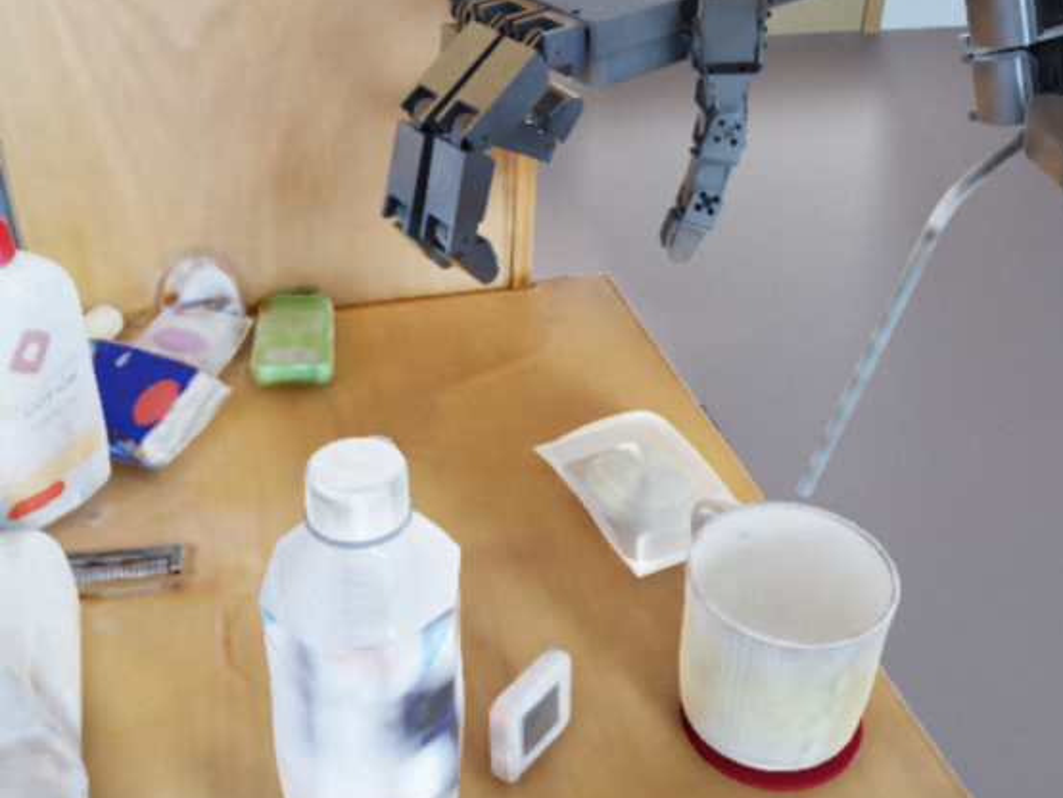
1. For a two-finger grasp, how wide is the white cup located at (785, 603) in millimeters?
81 millimetres.
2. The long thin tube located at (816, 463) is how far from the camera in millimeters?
488 millimetres.
